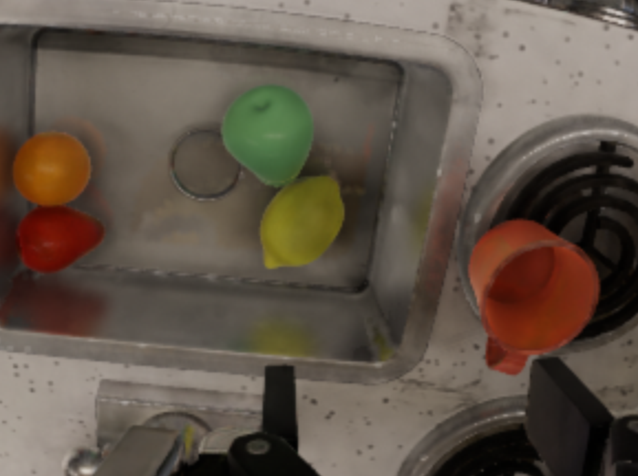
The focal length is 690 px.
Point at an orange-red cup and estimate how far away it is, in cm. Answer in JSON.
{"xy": [548, 283], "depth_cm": 32.9}
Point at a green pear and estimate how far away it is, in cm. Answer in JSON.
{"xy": [259, 120], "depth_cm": 33.1}
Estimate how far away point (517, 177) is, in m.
0.316
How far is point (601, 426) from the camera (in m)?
0.130
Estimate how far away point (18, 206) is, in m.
0.365
